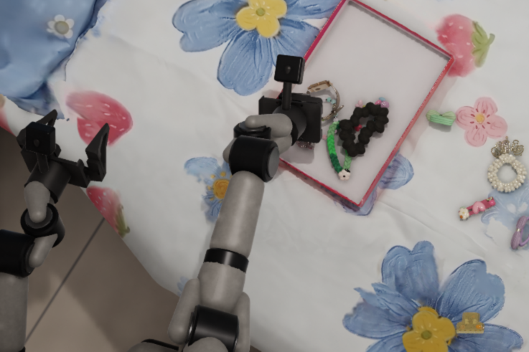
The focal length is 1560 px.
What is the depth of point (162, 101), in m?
2.62
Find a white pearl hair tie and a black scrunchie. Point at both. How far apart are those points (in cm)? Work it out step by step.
White pearl hair tie: pixel (510, 187), depth ≈ 247.3 cm
Black scrunchie: pixel (344, 127), depth ≈ 251.8 cm
Offset across the image ≈ 27.9 cm
Depth offset = 251.8 − 247.3 = 4.5 cm
Total distance = √(offset across the image² + depth offset²) = √(27.9² + 4.5²) = 28.3 cm
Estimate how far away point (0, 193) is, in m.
3.11
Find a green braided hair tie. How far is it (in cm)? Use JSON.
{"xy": [341, 172], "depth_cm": 253.3}
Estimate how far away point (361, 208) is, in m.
2.53
